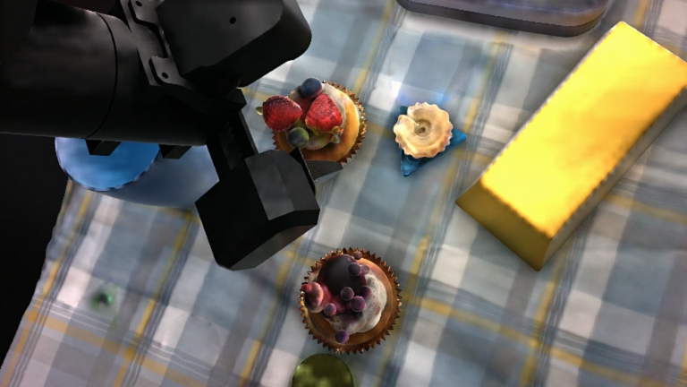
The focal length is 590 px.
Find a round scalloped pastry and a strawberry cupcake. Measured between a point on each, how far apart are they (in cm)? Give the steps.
Round scalloped pastry: at (433, 125), depth ≈ 41.6 cm
Strawberry cupcake: at (323, 124), depth ≈ 38.0 cm
Offset in the image plane ≈ 7.7 cm
Depth offset = 41.6 − 38.0 = 3.6 cm
Straight-line distance = √(offset in the image plane² + depth offset²) = √(7.7² + 3.6²) = 8.5 cm
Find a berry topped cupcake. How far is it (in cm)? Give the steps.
Position in the image: (332, 292)
Opposite edges: (321, 257), (379, 344)
Size in the image = √((379 − 321)² + (344 − 257)²) = 105 px
Real size ≈ 6.8 cm
Distance = focal length × real size / size in the image = 590 × 6.8 / 105 = 38.2 cm
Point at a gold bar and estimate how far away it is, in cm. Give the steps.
Position in the image: (612, 106)
Opposite edges: (496, 237), (663, 47)
Size in the image = √((663 − 496)² + (237 − 47)²) = 253 px
Real size ≈ 15.8 cm
Distance = focal length × real size / size in the image = 590 × 15.8 / 253 = 36.8 cm
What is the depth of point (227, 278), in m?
0.43
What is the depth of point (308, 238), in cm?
43.0
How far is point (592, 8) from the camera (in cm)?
39.4
